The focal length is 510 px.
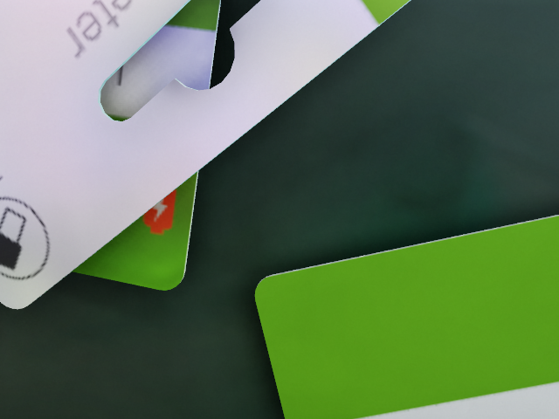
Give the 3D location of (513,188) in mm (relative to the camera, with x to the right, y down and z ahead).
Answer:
(47, -4, 102)

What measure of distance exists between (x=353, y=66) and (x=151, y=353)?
0.072 metres

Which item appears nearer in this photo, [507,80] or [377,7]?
[377,7]

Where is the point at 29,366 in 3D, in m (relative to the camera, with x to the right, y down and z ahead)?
(-0.053, 0.033, 0.107)

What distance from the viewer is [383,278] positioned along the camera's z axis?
92 mm

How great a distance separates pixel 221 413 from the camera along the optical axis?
0.109 meters

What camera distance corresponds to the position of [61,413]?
109 mm

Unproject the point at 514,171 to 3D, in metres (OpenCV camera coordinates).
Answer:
(0.047, -0.008, 0.102)

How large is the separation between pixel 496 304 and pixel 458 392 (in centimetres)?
1.8

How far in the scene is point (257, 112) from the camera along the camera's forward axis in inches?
2.47

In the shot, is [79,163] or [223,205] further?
[223,205]

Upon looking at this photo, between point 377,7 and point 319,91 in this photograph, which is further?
point 319,91

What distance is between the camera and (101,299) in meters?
0.105

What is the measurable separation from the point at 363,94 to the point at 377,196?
0.81 inches

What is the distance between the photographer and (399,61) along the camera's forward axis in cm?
9.8

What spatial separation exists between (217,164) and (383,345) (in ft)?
0.155

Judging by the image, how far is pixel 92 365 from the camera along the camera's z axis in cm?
10.7

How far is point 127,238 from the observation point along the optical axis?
8.8 centimetres

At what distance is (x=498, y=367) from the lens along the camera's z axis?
0.094 meters

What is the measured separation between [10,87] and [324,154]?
0.056m
